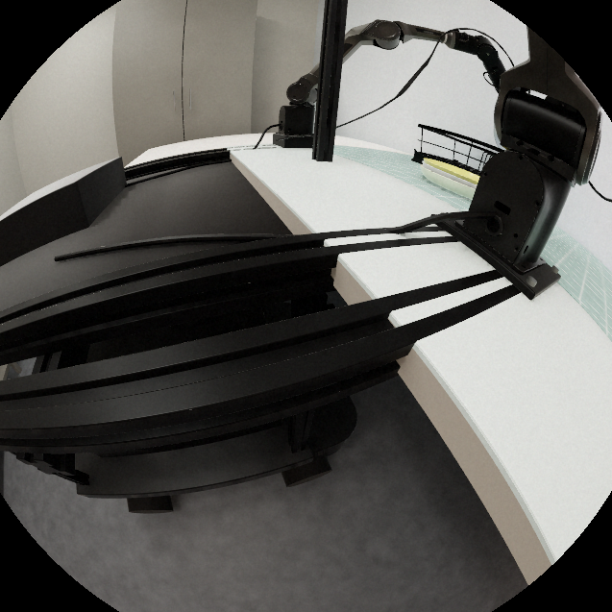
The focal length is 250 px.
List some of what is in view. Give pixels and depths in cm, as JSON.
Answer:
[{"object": "yellow plate", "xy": [473, 177], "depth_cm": 41.8}, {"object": "pale green plate", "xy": [446, 182], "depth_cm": 33.4}, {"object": "black dish rack", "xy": [455, 139], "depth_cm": 65.4}]

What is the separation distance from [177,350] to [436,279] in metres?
0.14

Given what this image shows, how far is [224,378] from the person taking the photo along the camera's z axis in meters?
0.08

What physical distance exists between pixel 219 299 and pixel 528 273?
0.776 feet

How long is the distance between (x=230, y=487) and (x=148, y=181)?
0.85m

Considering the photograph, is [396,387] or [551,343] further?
[396,387]

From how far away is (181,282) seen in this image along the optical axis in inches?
4.62

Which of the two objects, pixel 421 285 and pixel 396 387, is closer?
pixel 421 285

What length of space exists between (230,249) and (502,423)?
0.17 meters

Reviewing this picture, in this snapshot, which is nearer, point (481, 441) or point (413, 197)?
point (481, 441)

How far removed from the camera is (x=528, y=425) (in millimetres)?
65

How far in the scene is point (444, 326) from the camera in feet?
0.34

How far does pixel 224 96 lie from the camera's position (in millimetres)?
1095

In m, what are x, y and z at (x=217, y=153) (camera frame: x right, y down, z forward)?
(-0.215, -0.372, 0.493)

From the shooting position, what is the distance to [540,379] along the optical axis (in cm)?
8.1

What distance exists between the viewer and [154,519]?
1.488 ft

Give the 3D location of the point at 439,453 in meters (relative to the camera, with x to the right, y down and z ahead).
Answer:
(0.482, 0.533, 0.686)

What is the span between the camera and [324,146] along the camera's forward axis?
378mm
